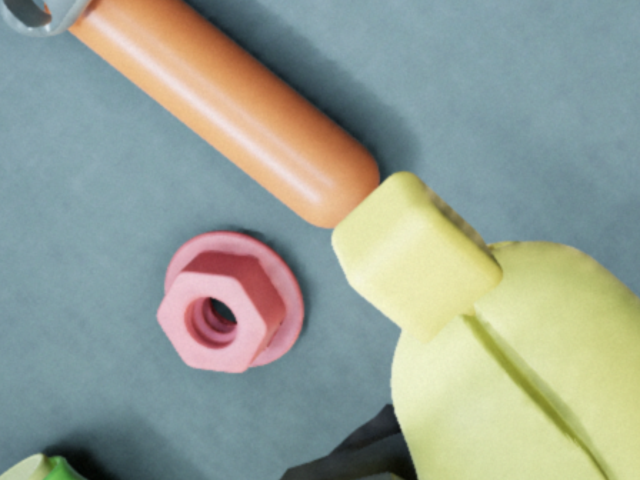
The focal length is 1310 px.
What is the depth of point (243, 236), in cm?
29.6
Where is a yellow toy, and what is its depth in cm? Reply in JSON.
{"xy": [489, 347], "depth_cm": 10.7}
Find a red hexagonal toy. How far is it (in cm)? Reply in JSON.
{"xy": [196, 276], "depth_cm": 28.9}
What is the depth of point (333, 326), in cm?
30.1
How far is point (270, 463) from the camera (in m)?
0.317
